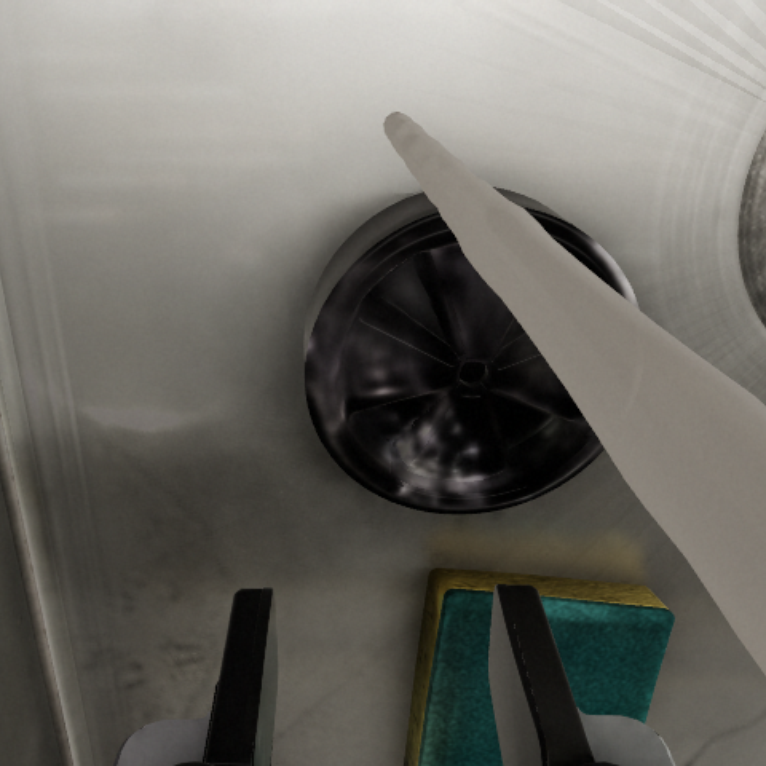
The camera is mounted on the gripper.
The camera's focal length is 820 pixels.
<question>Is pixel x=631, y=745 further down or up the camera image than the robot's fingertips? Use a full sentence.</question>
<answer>In the camera image, pixel x=631, y=745 appears further down.</answer>
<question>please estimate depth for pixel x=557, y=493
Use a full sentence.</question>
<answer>Pixel x=557, y=493 has a depth from the camera of 0.256 metres.</answer>
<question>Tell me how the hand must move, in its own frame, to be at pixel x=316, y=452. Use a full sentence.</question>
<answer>The TCP reaches pixel x=316, y=452 after a tool-frame translation of 0.016 metres to the left, 0.021 metres down and 0.099 metres forward.</answer>
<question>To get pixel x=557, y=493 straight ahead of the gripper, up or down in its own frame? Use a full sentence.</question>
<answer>For pointing at pixel x=557, y=493, the required vertical shift in the gripper's frame is down.</answer>
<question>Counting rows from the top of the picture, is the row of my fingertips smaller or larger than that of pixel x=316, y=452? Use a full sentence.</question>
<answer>The row number is larger for the fingertips.</answer>
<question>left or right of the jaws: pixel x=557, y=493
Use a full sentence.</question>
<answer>Relative to my fingers, pixel x=557, y=493 is on my right.</answer>
